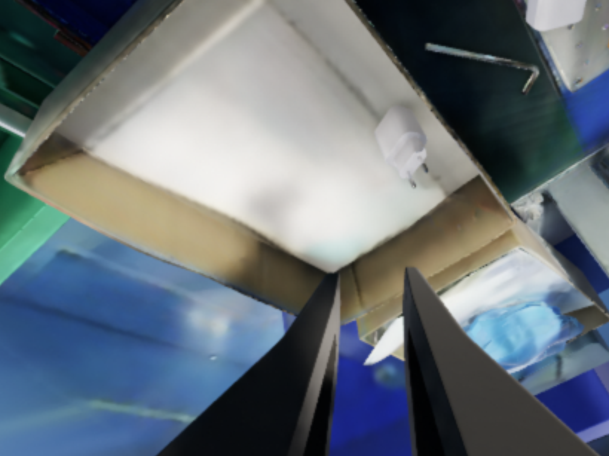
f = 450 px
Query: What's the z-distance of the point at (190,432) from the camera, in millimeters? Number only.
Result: 63
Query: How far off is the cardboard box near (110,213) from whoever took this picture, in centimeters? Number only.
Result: 36.2
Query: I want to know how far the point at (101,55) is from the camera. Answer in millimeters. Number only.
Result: 291
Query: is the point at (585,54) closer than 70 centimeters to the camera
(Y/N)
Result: Y.
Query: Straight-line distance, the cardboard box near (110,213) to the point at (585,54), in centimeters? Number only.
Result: 43.5
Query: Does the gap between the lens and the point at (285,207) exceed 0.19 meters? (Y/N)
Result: Y.
